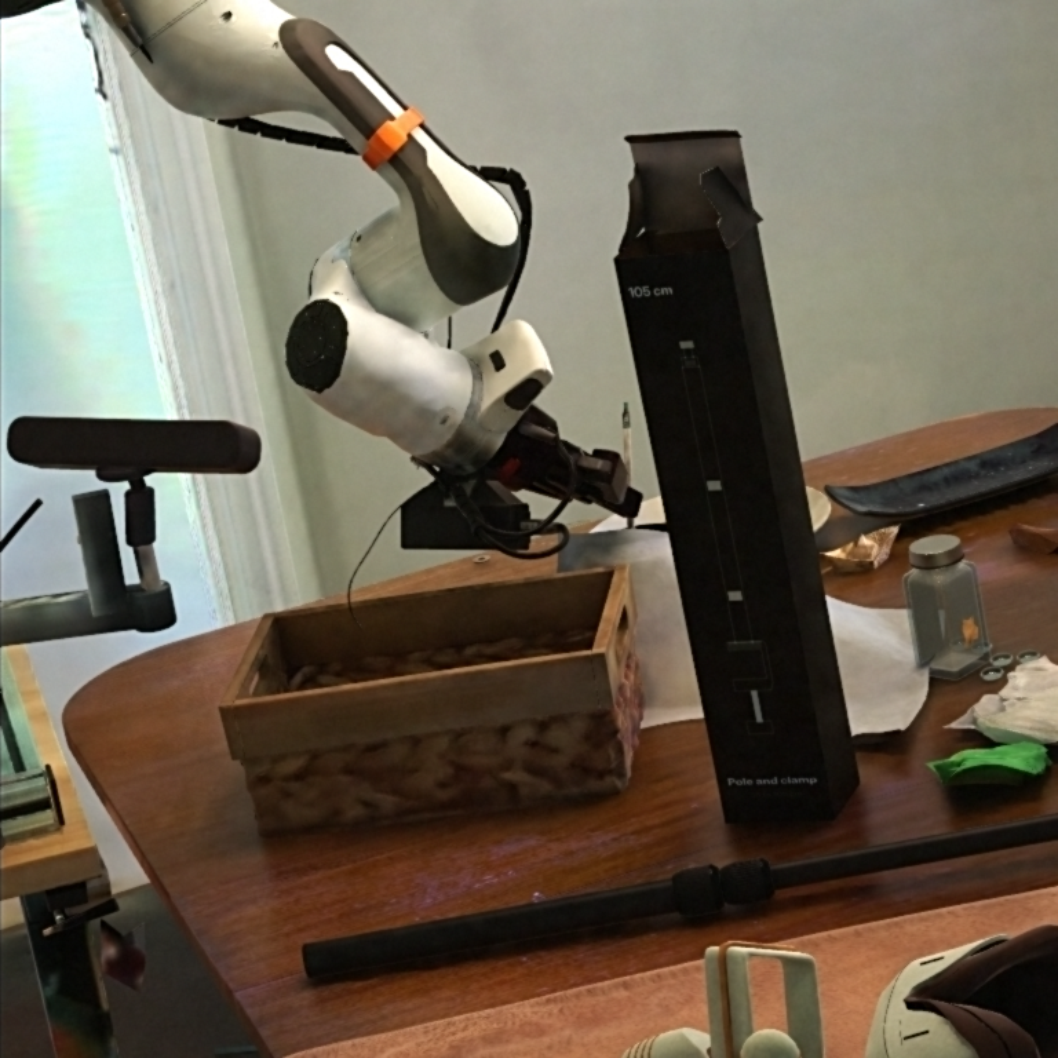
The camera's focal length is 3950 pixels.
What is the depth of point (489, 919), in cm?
274.8
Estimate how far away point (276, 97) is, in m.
3.030
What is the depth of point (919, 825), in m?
2.822
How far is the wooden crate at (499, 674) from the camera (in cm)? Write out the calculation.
Real size ≈ 32.3 cm
Edge pixels: (225, 734), (640, 676)
Size in the image = √((640 − 225)² + (734 − 676)²) = 419 px
Distance from the camera = focal length × real size ÷ size in the image = 3950 × 32.3 ÷ 419 = 304.5 cm
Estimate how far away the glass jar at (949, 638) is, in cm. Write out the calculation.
Real size ≈ 8.9 cm
Edge pixels: (938, 569), (957, 680)
Size in the image = √((957 − 938)² + (680 − 569)²) = 113 px
Distance from the camera = focal length × real size ÷ size in the image = 3950 × 8.9 ÷ 113 = 311.1 cm
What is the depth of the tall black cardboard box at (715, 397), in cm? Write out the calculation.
Real size ≈ 50.7 cm
Edge pixels: (669, 132), (789, 822)
Size in the image = √((789 − 669)² + (822 − 132)²) = 700 px
Distance from the camera = focal length × real size ÷ size in the image = 3950 × 50.7 ÷ 700 = 286.1 cm
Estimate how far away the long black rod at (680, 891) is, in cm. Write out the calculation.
Real size ≈ 3.1 cm
Edge pixels: (677, 872), (685, 915)
Size in the image = √((685 − 677)² + (915 − 872)²) = 44 px
Distance from the camera = focal length × real size ÷ size in the image = 3950 × 3.1 ÷ 44 = 278.3 cm
